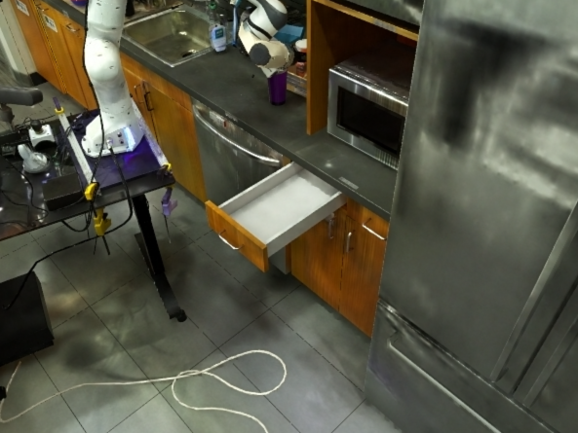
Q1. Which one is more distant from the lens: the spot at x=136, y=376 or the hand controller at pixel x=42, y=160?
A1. That's the spot at x=136, y=376.

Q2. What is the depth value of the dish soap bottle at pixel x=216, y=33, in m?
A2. Around 2.35 m.

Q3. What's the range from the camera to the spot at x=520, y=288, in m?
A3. Depth: 1.14 m.

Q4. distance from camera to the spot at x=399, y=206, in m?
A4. Roughly 1.31 m.

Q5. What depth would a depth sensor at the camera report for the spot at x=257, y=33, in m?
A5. It's roughly 1.65 m from the lens.

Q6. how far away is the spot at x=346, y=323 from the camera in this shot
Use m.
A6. 2.35 m or so.

